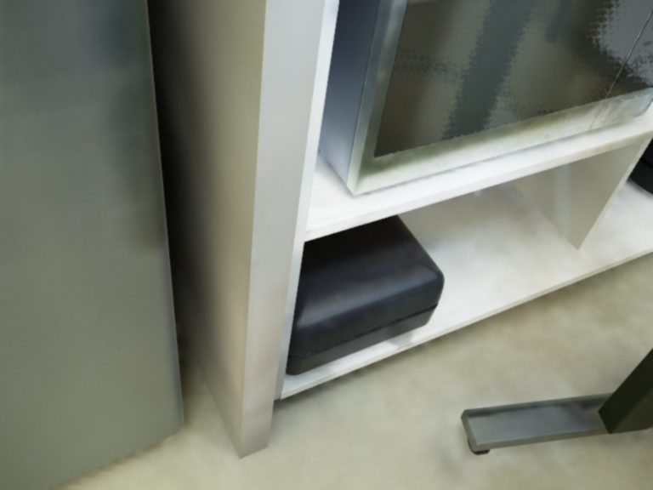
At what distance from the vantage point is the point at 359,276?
1010 mm

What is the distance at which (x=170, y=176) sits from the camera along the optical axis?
96.3 cm

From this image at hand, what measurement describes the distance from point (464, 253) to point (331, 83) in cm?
62.1

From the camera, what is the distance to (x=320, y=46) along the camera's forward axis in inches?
22.63

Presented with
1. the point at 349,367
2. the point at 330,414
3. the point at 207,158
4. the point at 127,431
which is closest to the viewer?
the point at 207,158

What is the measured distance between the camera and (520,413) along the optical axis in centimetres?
111.3

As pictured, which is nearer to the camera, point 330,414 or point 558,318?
point 330,414

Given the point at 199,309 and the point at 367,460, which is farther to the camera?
the point at 367,460

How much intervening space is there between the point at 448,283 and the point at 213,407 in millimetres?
485

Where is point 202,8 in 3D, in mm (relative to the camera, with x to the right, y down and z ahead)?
(-119, -229, 626)

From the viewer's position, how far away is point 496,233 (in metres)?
1.332

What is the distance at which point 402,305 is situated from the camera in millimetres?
1033

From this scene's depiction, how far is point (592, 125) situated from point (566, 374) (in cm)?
55.4

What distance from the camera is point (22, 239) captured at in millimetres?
602

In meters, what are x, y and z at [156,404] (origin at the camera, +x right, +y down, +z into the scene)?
(-0.241, 0.226, 0.920)

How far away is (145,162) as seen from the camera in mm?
612

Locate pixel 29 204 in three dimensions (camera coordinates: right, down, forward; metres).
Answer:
(-0.265, -0.036, 0.579)

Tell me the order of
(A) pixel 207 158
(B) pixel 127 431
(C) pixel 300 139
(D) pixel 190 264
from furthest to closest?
(D) pixel 190 264 → (B) pixel 127 431 → (A) pixel 207 158 → (C) pixel 300 139

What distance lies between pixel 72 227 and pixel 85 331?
6.45 inches

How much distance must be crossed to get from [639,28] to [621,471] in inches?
30.11

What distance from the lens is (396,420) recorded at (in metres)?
1.166

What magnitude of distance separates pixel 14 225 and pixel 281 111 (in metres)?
0.262

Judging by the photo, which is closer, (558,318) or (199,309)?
(199,309)
